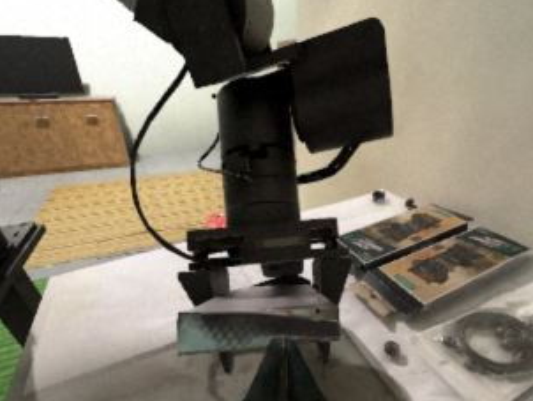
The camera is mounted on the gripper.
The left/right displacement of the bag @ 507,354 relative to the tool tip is 19.4 centimetres right.
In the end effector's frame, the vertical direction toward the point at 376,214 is down.
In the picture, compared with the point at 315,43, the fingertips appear lower.
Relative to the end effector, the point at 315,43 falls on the right.
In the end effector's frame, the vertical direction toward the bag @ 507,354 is down.
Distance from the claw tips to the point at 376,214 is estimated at 44.2 centimetres.
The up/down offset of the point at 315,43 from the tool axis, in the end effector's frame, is 10.8 centimetres up.
